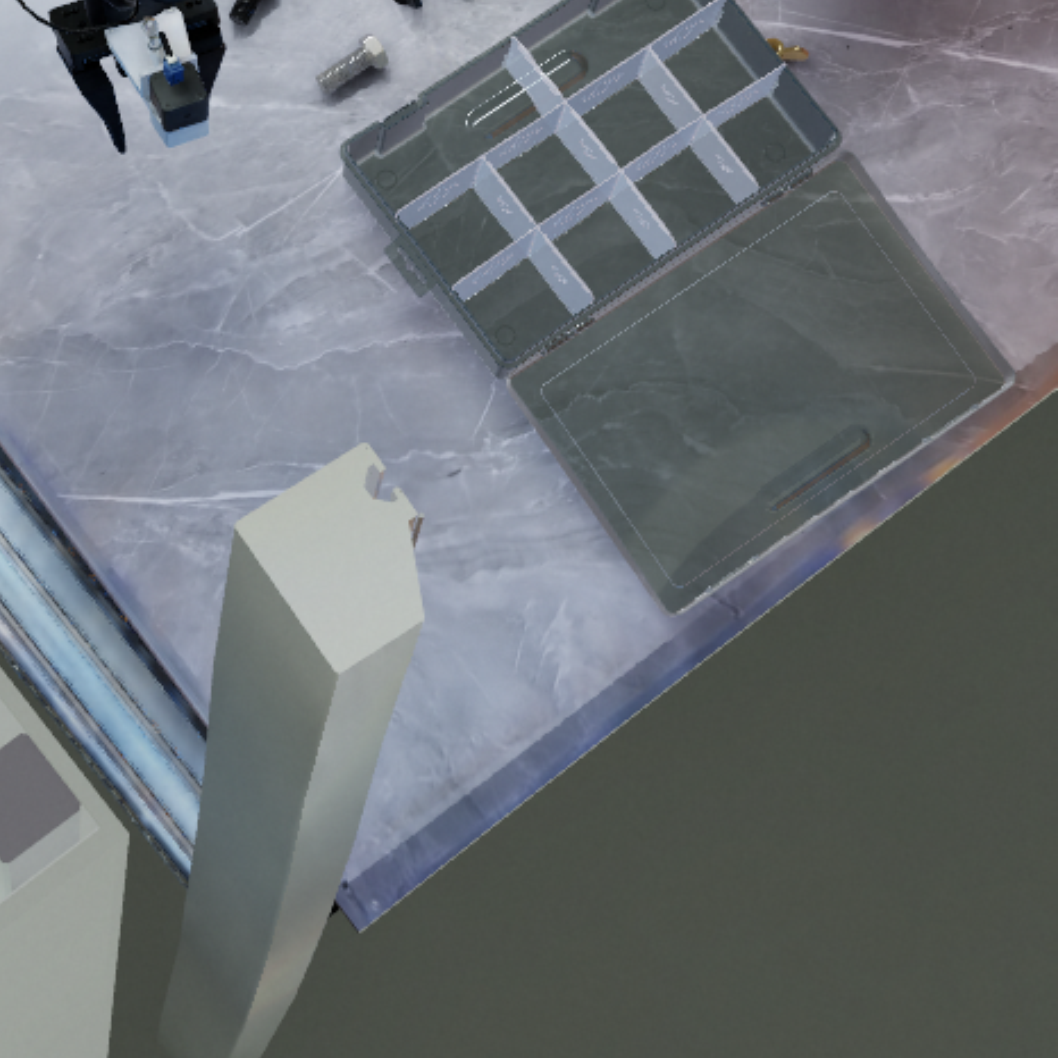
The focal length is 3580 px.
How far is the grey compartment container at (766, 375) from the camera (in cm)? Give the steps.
Actual span ~ 40.2 cm
Edges: (501, 41), (839, 503)
Apparent span = sqrt((839 - 501)**2 + (503 - 41)**2) = 572 px
Depth = focal length * actual span / apparent span = 3580 * 40.2 / 572 = 251.6 cm
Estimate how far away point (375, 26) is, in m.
2.562
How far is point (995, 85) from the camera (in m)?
2.565
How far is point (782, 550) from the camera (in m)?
2.472
